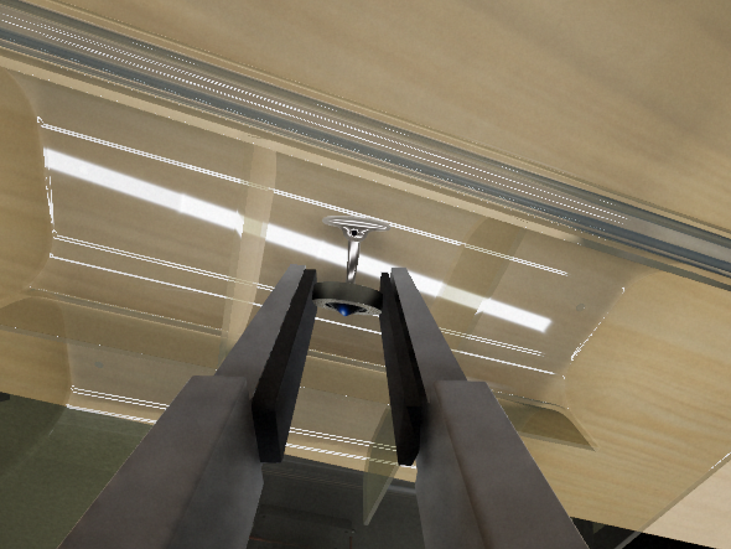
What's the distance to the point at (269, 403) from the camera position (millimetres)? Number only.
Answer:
38
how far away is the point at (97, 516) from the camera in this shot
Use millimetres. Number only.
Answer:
22
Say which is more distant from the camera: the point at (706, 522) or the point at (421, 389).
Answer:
point at (706, 522)
